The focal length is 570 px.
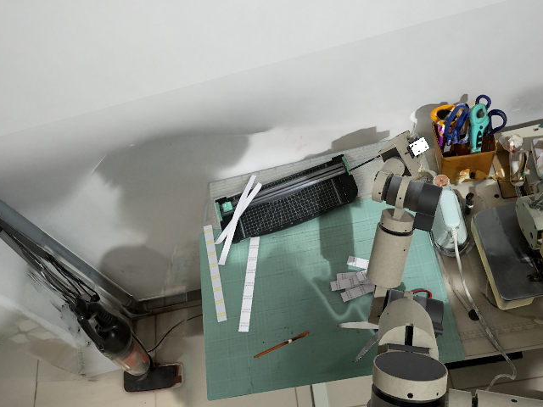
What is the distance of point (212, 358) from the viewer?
1386 millimetres

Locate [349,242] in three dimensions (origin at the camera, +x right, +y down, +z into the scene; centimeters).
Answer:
(19.8, 10.1, 144.7)

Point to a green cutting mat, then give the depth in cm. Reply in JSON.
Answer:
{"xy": [305, 303], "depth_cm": 139.7}

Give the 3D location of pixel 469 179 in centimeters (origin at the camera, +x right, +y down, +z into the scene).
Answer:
(50.0, -6.1, 144.0)

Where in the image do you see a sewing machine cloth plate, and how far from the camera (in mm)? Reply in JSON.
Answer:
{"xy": [509, 239], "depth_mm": 1261}

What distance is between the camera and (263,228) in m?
1.510

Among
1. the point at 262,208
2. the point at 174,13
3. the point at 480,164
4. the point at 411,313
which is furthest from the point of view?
the point at 262,208

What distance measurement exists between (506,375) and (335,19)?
0.973 m

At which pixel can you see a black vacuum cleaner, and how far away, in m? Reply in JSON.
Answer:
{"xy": [140, 376], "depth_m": 2.223}

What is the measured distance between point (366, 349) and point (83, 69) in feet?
2.903

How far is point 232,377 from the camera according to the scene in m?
1.352

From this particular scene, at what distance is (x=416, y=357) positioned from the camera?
0.884 meters

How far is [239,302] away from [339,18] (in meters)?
0.723

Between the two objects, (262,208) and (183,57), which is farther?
(262,208)

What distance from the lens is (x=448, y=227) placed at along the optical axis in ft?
4.236

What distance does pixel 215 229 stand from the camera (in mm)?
1557

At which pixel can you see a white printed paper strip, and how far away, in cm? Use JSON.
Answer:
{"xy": [243, 315], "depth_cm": 141.4}

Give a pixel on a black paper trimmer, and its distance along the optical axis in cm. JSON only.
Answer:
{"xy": [272, 202], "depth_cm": 154.1}

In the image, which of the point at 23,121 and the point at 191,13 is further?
the point at 23,121

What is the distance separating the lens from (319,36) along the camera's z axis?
47.70 inches

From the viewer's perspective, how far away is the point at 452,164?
4.534ft

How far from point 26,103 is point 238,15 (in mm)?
527
